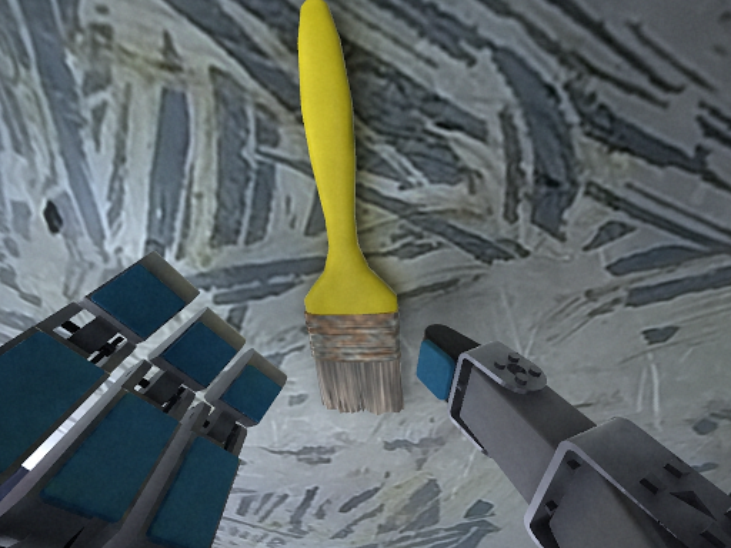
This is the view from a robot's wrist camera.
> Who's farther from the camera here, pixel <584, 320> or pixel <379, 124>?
Pixel <584, 320>
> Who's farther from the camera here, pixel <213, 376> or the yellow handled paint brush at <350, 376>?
The yellow handled paint brush at <350, 376>
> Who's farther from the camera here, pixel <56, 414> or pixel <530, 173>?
Pixel <530, 173>
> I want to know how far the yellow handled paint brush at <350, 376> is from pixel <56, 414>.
0.118 metres
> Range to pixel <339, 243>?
0.132 metres
